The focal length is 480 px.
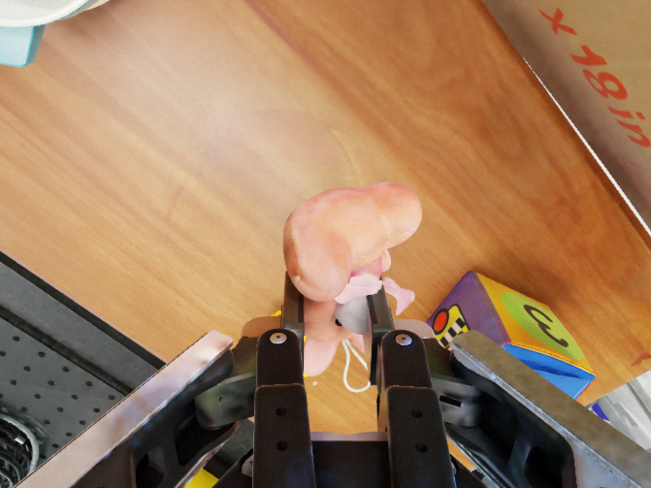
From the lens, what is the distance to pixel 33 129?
0.302m

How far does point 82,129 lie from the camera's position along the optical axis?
0.303 meters

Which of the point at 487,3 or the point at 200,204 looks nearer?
the point at 200,204

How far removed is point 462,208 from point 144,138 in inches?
8.56

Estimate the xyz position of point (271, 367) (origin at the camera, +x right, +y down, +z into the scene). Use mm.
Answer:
(-14, 31, 123)

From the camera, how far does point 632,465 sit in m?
0.098

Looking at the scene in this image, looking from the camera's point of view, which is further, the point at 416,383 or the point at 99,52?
the point at 99,52

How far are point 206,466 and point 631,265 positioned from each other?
0.431m

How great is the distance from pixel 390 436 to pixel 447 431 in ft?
0.142

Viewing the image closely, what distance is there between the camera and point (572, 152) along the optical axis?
0.321m

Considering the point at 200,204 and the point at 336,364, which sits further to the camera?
the point at 336,364

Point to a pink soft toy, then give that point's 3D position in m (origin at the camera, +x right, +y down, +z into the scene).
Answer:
(340, 258), at (0.004, 0.004, 0.144)

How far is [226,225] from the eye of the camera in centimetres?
33.9

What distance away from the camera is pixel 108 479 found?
0.307 feet

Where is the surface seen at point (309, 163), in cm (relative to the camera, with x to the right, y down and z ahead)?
(-1.1, -5.3, 31.9)

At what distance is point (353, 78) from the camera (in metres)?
0.294

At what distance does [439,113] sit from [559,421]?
233 mm

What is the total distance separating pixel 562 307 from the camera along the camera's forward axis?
1.252 ft
